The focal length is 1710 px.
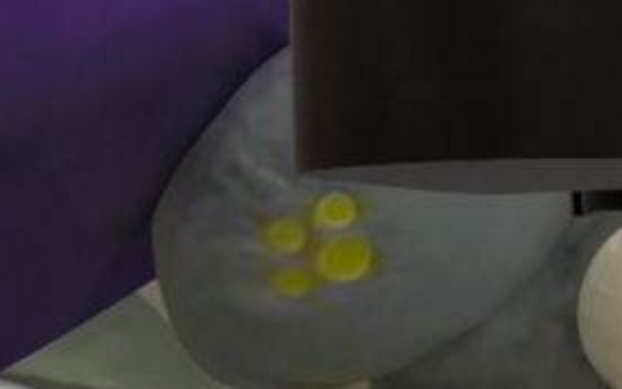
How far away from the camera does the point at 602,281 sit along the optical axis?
79.6cm

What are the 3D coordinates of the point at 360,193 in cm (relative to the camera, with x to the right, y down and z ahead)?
(2.3, -0.1, 79.7)

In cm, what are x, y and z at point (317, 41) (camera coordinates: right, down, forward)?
(0.0, -0.4, 4.9)

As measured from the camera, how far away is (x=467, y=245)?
0.823m

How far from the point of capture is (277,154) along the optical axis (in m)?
0.798

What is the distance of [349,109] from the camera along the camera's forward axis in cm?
4.8

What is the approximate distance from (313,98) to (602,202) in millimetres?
27

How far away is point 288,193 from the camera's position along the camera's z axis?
2.621 ft

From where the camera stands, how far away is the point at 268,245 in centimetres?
81.0

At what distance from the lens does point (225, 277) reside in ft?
2.718

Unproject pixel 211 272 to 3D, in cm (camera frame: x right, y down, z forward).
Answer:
(-4.8, 3.8, 83.2)

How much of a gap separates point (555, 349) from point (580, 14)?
79.9 cm

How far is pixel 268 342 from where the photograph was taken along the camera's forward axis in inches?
33.34

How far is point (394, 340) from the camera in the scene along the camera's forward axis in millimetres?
851
